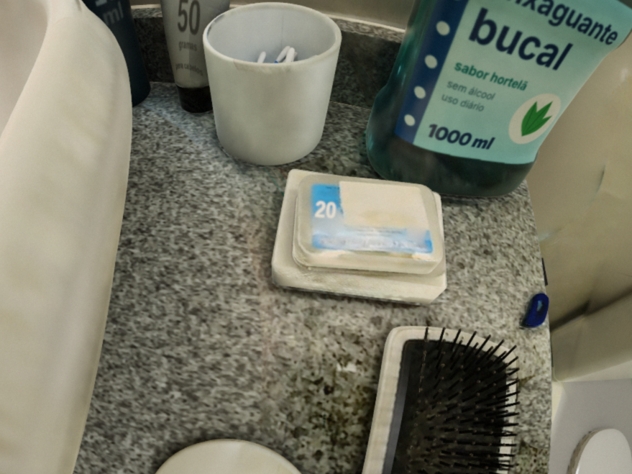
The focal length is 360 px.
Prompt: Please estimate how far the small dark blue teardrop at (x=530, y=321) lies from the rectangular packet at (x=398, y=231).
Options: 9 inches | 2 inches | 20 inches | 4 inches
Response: 4 inches

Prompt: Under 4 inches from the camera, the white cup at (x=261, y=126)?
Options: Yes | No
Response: No

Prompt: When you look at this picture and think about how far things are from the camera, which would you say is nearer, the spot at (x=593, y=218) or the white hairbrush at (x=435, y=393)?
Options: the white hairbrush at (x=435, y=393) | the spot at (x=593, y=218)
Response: the white hairbrush at (x=435, y=393)

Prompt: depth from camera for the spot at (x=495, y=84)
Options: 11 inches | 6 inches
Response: 6 inches

